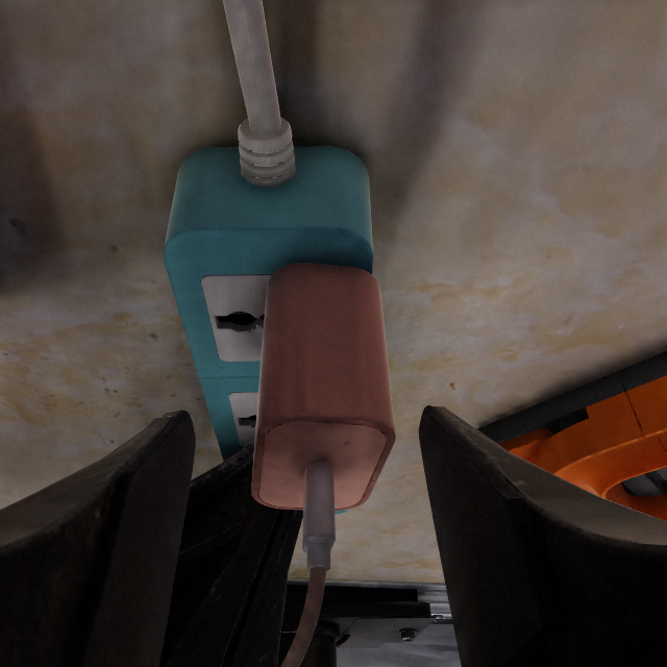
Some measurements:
Taken left-right from the claw, the power cord at column 252, row 78 is located one centimetre left.
The spot at column 446, row 17 lies to the gripper's right.
Along the tool axis, the power cord at column 252, row 78 sits beyond the tool tip by four centimetres.
The off-center distance of the spot at column 73, row 416 from the gripper centerline is ten centimetres left.
